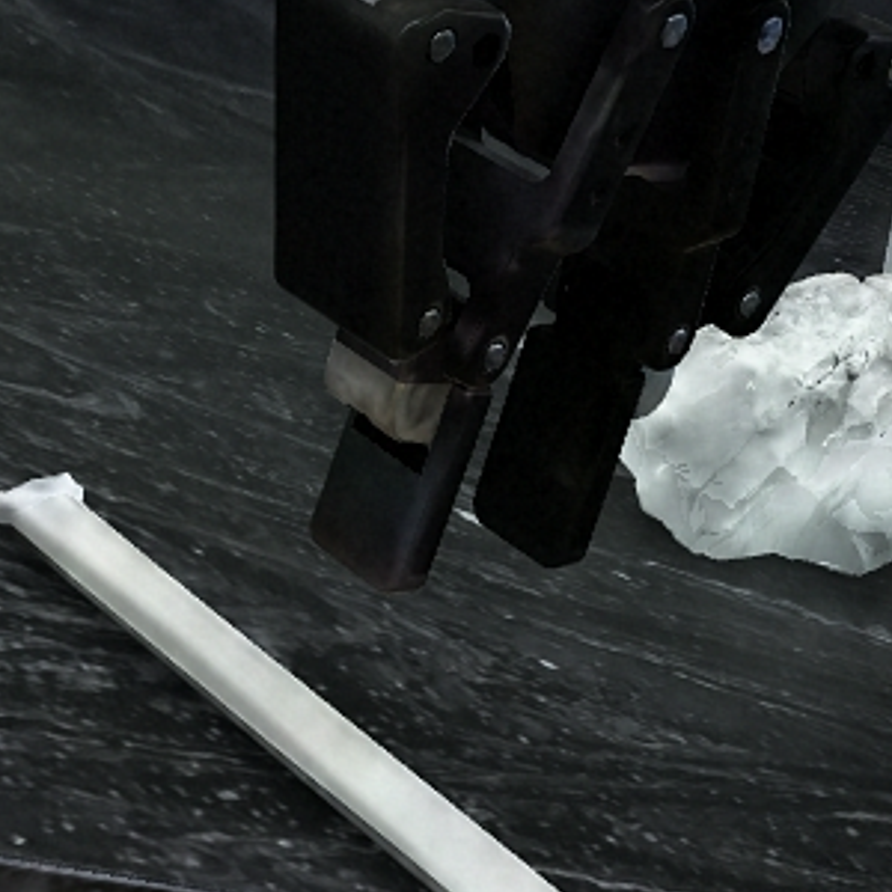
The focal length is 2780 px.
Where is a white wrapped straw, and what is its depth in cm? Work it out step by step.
Location: (162, 619)
Edges: (249, 736), (297, 680)
Size in pixels = √((297 − 249)² + (736 − 680)²) = 74 px
True size ≈ 1.3 cm
Depth = focal length × true size ÷ size in pixels = 2780 × 1.3 ÷ 74 = 48.8 cm
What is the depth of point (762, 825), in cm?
52.6
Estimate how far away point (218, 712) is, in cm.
49.9
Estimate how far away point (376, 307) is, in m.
0.407
